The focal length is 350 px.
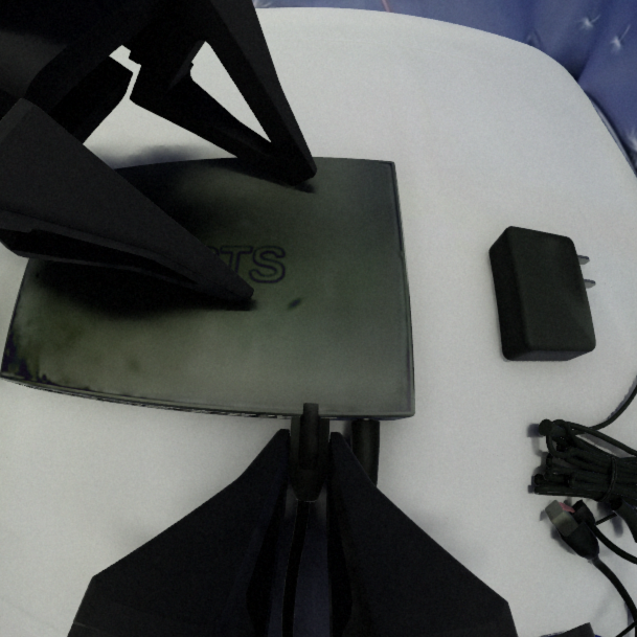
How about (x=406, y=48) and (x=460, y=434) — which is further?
(x=406, y=48)

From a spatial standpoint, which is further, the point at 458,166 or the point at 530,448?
the point at 458,166

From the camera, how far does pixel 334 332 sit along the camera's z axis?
0.105 m

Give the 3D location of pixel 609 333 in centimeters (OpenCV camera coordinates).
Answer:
(14.8, 0.8, 13.4)

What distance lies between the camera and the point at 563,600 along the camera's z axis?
0.091 meters

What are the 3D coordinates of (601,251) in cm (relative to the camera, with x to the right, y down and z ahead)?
(16.2, -3.8, 15.0)

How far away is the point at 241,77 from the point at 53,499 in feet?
0.572

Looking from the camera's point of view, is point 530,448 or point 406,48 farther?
point 406,48

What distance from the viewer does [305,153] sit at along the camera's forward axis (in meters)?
0.104

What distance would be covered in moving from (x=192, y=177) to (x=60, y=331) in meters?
0.079

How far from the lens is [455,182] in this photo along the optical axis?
0.159 meters

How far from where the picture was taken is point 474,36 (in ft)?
0.751

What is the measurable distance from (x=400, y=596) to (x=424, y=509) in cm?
8.7

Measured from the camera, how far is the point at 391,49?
20.5cm

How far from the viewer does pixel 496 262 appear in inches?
5.36

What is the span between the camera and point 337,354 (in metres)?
0.103

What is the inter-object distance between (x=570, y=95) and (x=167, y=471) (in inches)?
15.39
